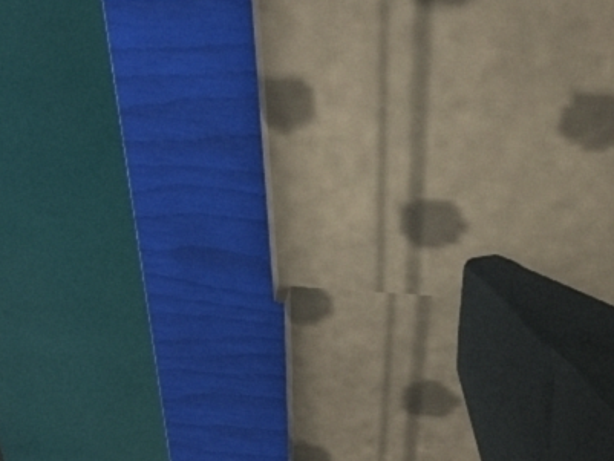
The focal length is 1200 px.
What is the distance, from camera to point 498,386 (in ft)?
0.325

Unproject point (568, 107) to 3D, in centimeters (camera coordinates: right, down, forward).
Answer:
(2.9, -1.4, 13.4)

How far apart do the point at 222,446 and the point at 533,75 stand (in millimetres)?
92

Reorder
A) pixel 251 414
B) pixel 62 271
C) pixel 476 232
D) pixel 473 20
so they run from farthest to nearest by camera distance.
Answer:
pixel 62 271 > pixel 251 414 > pixel 476 232 > pixel 473 20

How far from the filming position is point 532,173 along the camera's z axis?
0.142 meters

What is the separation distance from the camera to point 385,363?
0.557ft

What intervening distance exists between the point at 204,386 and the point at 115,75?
0.060m

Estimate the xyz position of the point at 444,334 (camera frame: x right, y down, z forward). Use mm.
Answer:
(19, 14, 164)

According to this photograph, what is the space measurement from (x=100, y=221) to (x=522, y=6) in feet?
0.617

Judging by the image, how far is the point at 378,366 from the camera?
171 millimetres

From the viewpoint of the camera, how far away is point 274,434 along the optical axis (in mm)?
193

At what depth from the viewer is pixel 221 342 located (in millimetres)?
179

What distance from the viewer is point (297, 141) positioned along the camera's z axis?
0.143 m

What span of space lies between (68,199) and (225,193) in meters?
0.145

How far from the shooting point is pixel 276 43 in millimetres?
133

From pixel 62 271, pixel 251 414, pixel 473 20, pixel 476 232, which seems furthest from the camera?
pixel 62 271

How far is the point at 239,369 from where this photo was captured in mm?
183

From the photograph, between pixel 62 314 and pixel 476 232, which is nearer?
pixel 476 232

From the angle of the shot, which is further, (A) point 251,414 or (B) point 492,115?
(A) point 251,414

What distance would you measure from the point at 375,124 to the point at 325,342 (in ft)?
0.133

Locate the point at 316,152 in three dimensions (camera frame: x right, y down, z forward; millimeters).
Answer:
(1, -9, 144)

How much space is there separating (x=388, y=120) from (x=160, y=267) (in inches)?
1.82
